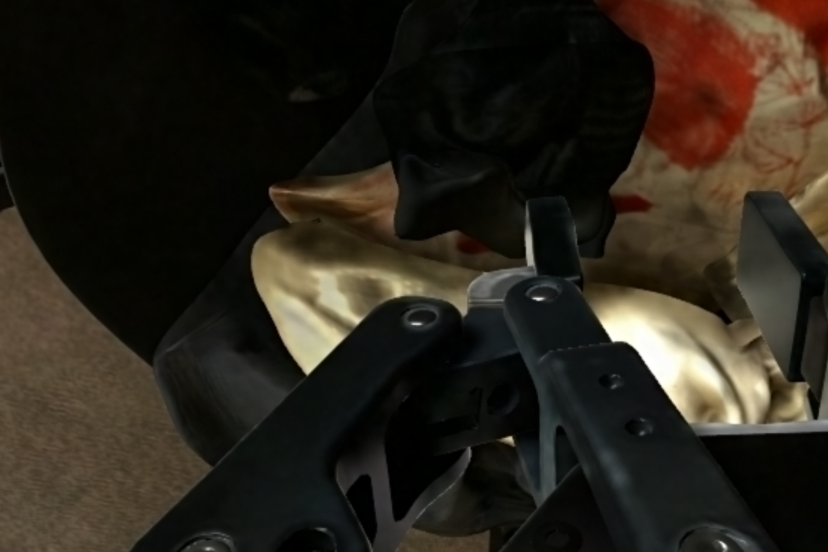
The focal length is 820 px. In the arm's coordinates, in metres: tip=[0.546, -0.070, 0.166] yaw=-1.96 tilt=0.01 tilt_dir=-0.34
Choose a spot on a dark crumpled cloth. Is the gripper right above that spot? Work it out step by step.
Dark crumpled cloth: at (495, 83)
Spot straight below the gripper: (603, 130)
Offset right in the image ≈ -0.031 m
Offset up in the image ≈ 0.014 m
Image right, in the arm's axes = (cos(yaw), sin(yaw)) = (cos(-1.96), sin(-1.96)) = (-0.379, -0.925)
Image up, in the arm's axes = (-sin(yaw), cos(yaw)) = (0.925, -0.379)
Move = offset right × image right + offset up × image up = -0.031 × (-0.379, -0.925) + 0.014 × (0.925, -0.379) = (0.025, 0.023) m
Target = tip + move = (0.546, -0.070) + (0.025, 0.023) = (0.571, -0.047) m
Length of the move = √(0.025² + 0.023²) = 0.034 m
Lined up (within 0.02 m)? 0.034 ≥ 0.02, so no
